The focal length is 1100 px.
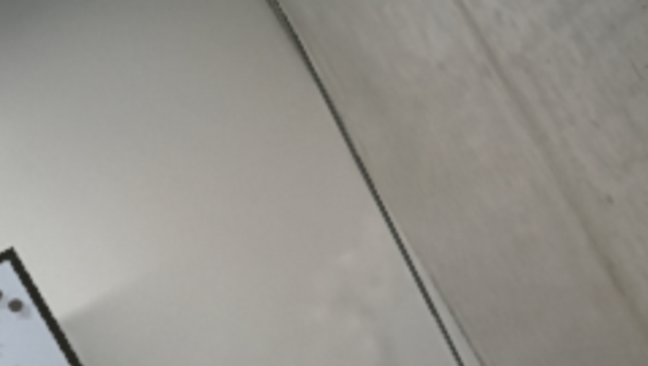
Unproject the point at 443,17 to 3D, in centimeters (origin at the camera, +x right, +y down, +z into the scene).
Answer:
(21.8, -29.9, 200.1)

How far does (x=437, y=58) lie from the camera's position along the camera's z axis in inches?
82.67

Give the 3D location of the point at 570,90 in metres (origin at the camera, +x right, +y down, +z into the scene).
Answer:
(0.392, -0.148, 1.726)

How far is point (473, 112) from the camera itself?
2074 mm

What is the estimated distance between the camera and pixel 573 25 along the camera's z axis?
1.635 meters

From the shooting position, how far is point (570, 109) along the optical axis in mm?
1752

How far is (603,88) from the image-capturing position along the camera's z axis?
64.47 inches

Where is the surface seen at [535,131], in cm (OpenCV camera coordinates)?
(36.8, -9.1, 189.3)

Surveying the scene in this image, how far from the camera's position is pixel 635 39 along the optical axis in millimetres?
1510

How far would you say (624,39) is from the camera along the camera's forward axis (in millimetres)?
1533

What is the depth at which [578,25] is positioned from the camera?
1.622 metres

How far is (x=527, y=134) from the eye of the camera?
6.311 ft
